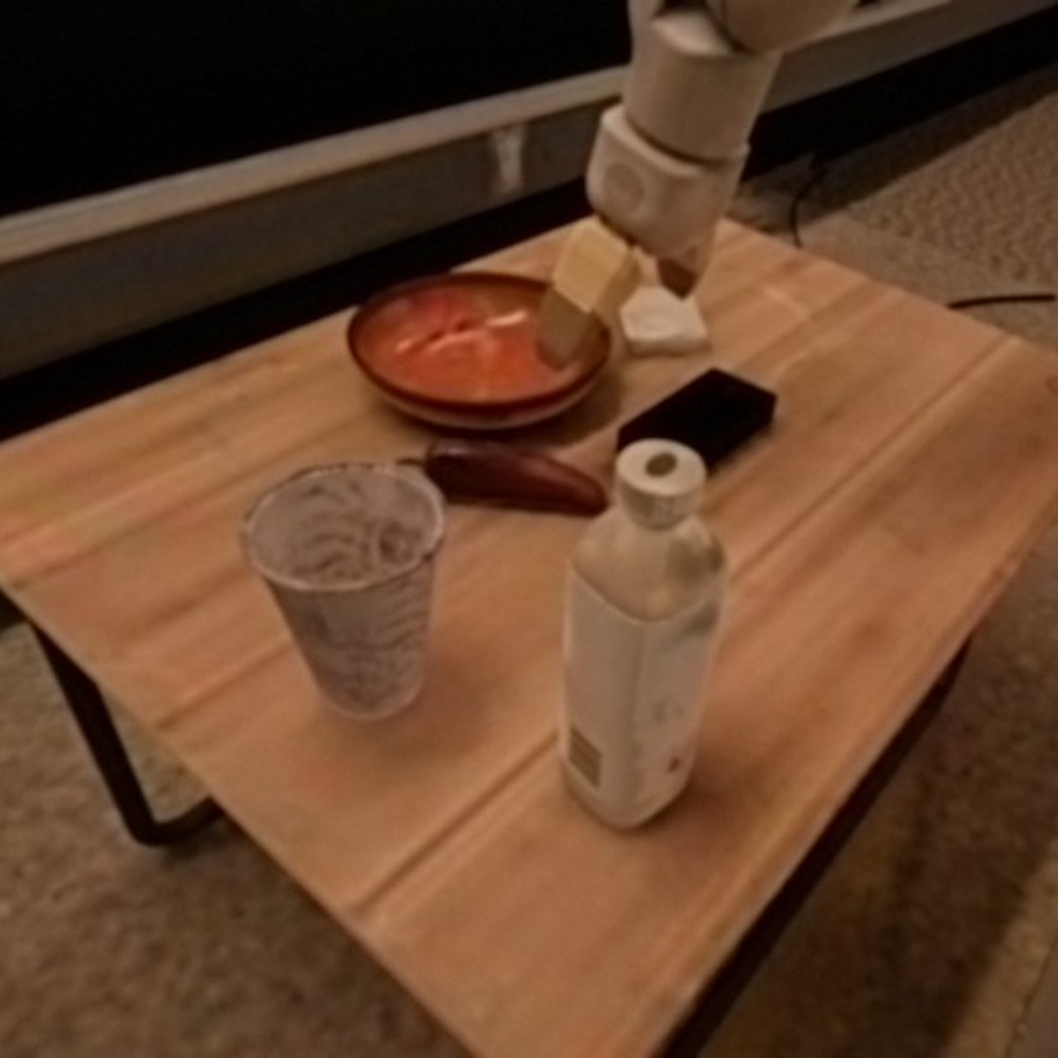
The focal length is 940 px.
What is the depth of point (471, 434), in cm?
72.9
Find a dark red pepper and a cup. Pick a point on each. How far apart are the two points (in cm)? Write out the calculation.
Dark red pepper: pixel (482, 469), depth ~ 64.7 cm
Cup: pixel (337, 608), depth ~ 44.0 cm
Gap across the image ~ 8.4 cm
Depth gap = 64.7 - 44.0 = 20.7 cm
Distance = sqrt(gap across the image**2 + depth gap**2) = sqrt(8.4**2 + 20.7**2) = 22.3 cm
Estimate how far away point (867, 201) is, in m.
2.40
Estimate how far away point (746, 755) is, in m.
0.53
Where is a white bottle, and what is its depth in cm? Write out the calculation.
Pixel: (641, 698)
Edge pixels: (564, 664), (710, 671)
Apparent size = sqrt((710 - 564)**2 + (671 - 664)**2) = 146 px
Physical size ~ 6.8 cm
Depth = focal length * physical size / apparent size = 940 * 6.8 / 146 = 43.8 cm
